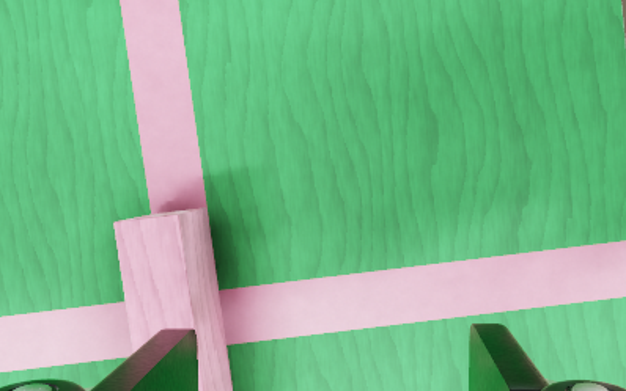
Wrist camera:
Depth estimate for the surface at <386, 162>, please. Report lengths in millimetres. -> 175 millimetres
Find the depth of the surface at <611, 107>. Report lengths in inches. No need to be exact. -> 7 inches
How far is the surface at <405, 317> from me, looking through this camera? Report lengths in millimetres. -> 176 millimetres
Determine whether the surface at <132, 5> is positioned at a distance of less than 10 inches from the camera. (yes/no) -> yes
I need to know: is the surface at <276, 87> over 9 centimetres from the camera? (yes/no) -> yes
